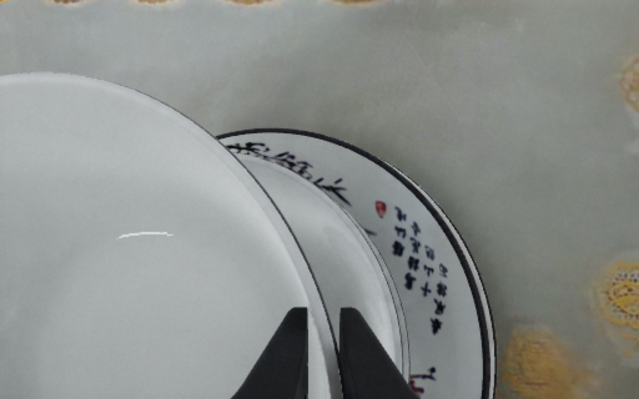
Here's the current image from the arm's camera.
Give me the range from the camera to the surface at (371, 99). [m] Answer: about 0.303 meters
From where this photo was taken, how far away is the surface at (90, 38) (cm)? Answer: about 36.1 centimeters
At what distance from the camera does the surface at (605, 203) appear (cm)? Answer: about 26.3 centimeters
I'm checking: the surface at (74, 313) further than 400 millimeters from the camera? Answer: no
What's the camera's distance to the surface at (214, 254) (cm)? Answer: about 16.5 centimeters
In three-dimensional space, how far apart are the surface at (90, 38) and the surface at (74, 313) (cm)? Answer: about 23.4 centimeters
